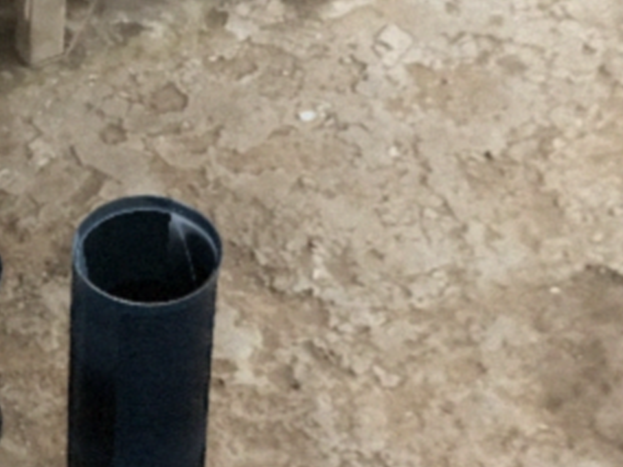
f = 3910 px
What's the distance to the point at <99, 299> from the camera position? Around 3.78 m.
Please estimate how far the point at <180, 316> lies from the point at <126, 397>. Around 0.12 m.
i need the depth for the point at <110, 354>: Around 3.84 m.
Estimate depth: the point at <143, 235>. Around 3.89 m.
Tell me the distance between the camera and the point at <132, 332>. Around 3.80 m.
